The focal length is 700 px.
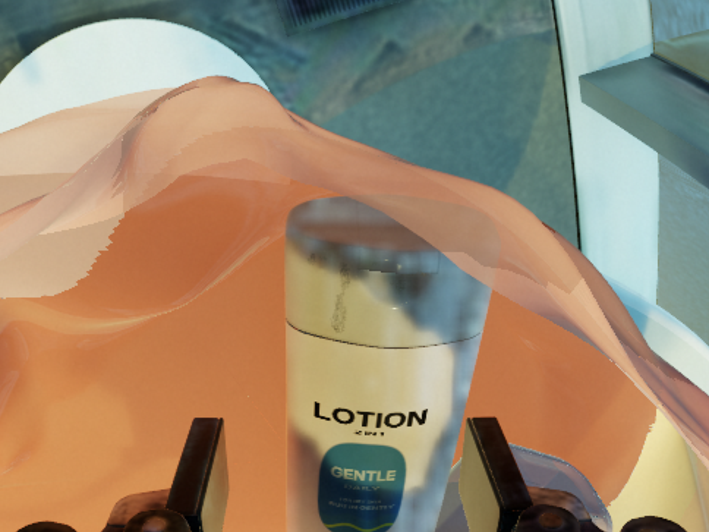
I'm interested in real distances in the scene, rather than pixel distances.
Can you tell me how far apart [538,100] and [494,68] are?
0.413 ft

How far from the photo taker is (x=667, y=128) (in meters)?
1.106

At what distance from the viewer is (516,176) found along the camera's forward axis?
1.449m

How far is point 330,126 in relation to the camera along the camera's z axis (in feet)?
4.223

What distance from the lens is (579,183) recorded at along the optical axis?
1.486m

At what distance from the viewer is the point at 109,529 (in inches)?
4.68

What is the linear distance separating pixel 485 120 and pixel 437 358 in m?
1.271

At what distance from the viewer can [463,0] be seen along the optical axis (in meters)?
1.222

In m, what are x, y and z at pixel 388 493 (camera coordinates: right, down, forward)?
(0.009, 0.059, 0.176)

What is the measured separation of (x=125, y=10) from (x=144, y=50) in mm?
76

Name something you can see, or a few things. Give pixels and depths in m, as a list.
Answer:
- white lotion bottle (403, 427): 0.163 m

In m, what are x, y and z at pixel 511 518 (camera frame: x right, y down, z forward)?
(0.030, 0.047, 0.124)

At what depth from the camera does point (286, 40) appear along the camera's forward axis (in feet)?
3.874

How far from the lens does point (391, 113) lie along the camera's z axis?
4.281 ft
